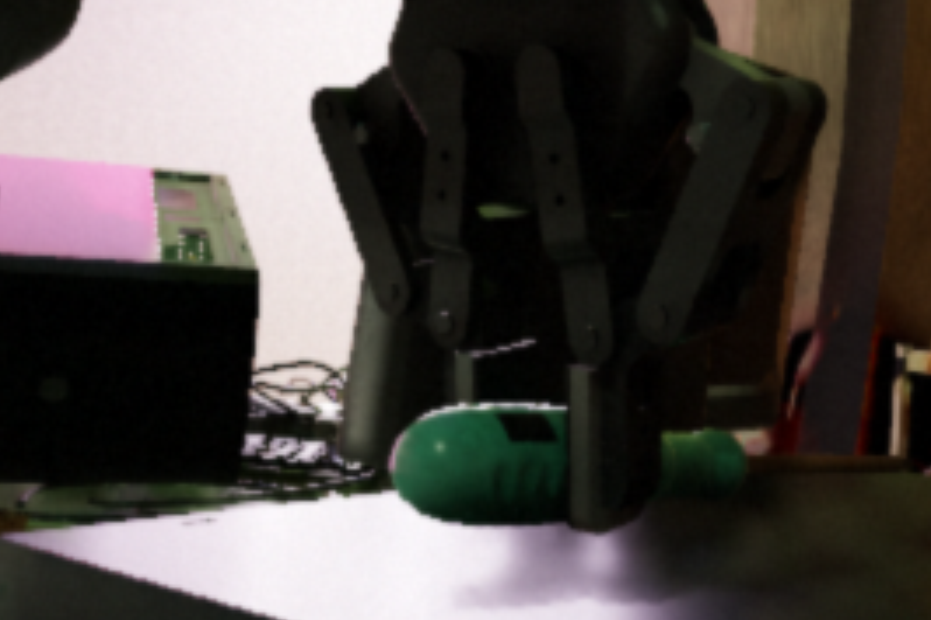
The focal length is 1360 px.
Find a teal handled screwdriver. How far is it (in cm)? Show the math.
Position in the image: (488, 439)
Edge pixels: (392, 465), (566, 465)
Size in the image = 566 - 392 = 174 px
Real size ~ 3.9 cm
Depth = focal length * real size / size in the image = 1360 * 3.9 / 174 = 30.5 cm
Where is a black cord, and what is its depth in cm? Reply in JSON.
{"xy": [246, 485], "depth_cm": 104.5}
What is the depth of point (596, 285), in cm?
29.1
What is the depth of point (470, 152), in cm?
30.4
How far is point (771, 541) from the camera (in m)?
0.42
